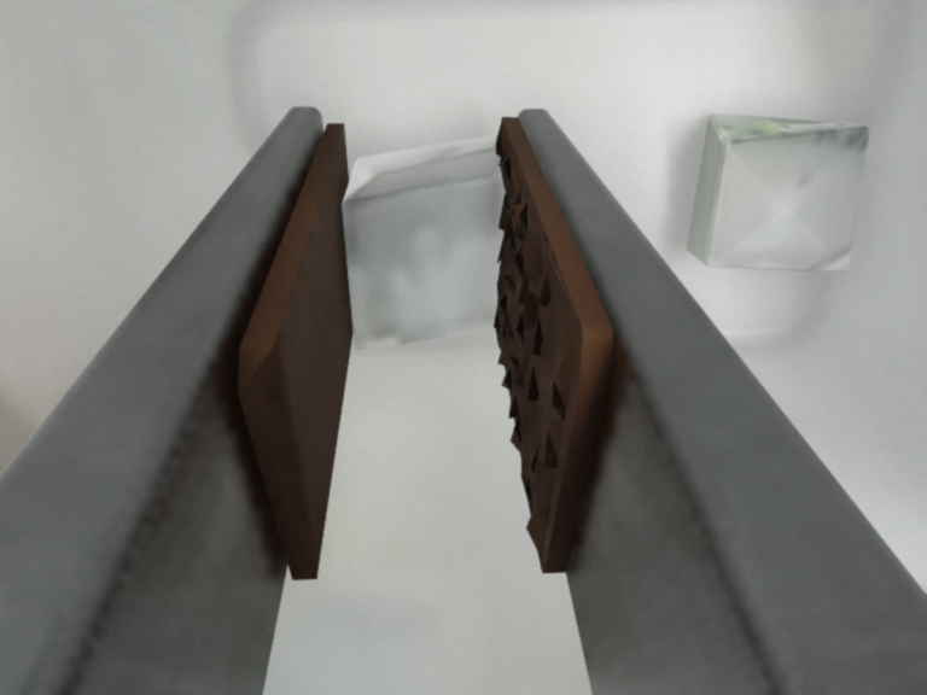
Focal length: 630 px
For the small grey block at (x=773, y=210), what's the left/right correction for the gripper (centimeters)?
Should be 5.3 cm to the right.
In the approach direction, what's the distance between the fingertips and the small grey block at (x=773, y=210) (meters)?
0.007 m along the approach axis.
